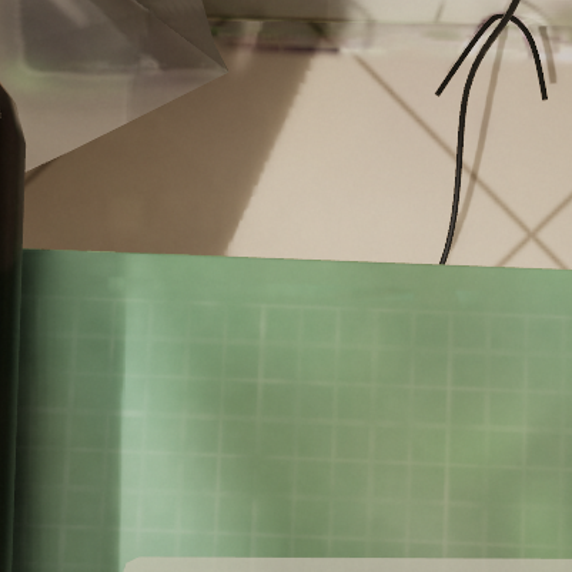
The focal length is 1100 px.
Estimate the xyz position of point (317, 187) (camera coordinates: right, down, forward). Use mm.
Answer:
(36, -114, 1267)

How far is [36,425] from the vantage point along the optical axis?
0.290 meters

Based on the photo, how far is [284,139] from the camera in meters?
1.274

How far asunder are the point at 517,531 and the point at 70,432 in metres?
0.120

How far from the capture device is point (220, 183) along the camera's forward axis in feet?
4.165

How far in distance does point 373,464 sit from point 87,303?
87 millimetres

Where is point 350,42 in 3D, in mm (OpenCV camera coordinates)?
(75, -286, 1284)

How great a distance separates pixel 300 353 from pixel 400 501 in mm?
47

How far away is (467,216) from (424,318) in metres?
0.987

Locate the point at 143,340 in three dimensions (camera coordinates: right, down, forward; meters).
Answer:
(-0.038, 0.014, 0.292)

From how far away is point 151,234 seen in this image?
4.150 feet

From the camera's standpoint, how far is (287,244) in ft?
4.134

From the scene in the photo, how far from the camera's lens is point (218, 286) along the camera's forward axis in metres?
0.293

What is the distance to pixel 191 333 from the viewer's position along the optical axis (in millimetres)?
292

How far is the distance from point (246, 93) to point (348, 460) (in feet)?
3.382

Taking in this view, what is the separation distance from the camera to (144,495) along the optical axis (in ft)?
0.944

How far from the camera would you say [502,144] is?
1267 mm

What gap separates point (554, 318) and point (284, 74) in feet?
3.368
